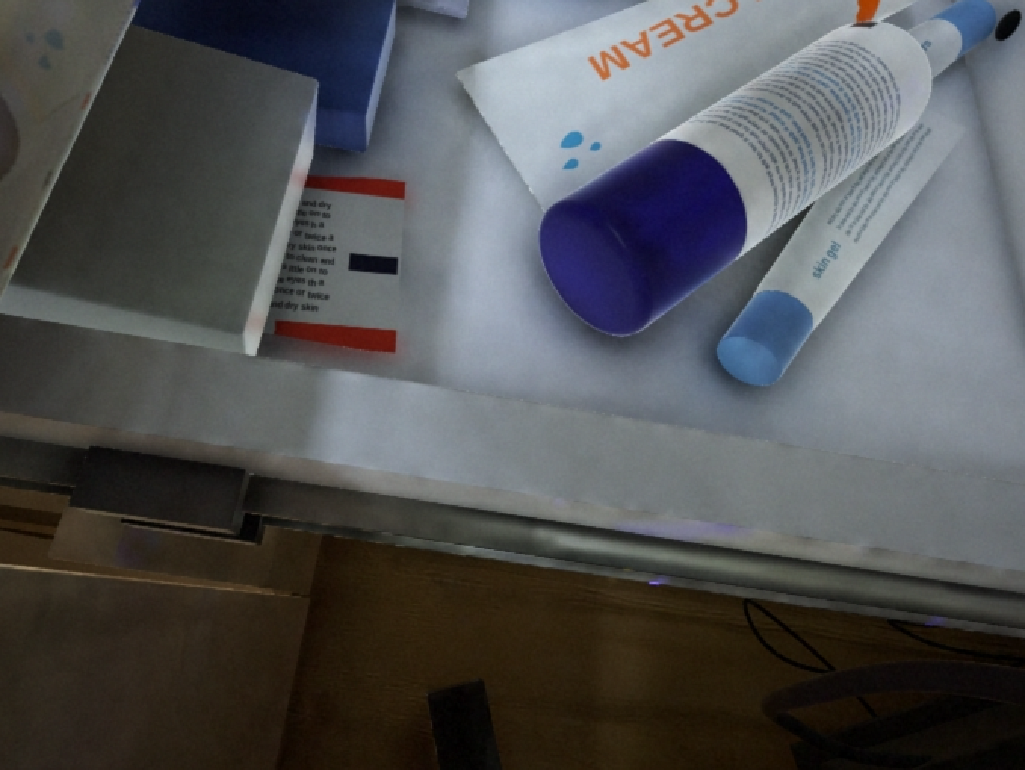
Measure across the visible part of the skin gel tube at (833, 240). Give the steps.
Physical size ≈ 2.1 cm
Edge pixels: (804, 218), (864, 263)
Apparent size = √((864 − 804)² + (263 − 218)²) = 75 px
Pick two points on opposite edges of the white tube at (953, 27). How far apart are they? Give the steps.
Physical size ≈ 1.6 cm
Edge pixels: (943, 10), (967, 51)
Apparent size = √((967 − 943)² + (51 − 10)²) = 48 px
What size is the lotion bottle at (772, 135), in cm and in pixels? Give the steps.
Physical size ≈ 12.1 cm
Edge pixels: (559, 295), (908, 34)
Apparent size = √((908 − 559)² + (295 − 34)²) = 436 px
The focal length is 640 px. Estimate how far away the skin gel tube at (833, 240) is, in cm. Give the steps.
Depth = focal length × physical size / apparent size = 640 × 2.1 / 75 = 17.9 cm
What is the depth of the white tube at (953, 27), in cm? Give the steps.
Depth = focal length × physical size / apparent size = 640 × 1.6 / 48 = 21.3 cm
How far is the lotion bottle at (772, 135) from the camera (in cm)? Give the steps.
Depth = focal length × physical size / apparent size = 640 × 12.1 / 436 = 17.8 cm
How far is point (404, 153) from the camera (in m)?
0.19
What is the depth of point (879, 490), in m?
0.11
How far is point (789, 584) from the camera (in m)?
0.13
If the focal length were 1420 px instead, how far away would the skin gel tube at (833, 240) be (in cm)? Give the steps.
Depth = focal length × physical size / apparent size = 1420 × 2.1 / 75 = 39.8 cm
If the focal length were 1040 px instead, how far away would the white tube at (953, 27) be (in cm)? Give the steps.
Depth = focal length × physical size / apparent size = 1040 × 1.6 / 48 = 34.7 cm
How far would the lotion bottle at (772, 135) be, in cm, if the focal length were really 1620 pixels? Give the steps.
Depth = focal length × physical size / apparent size = 1620 × 12.1 / 436 = 45.0 cm
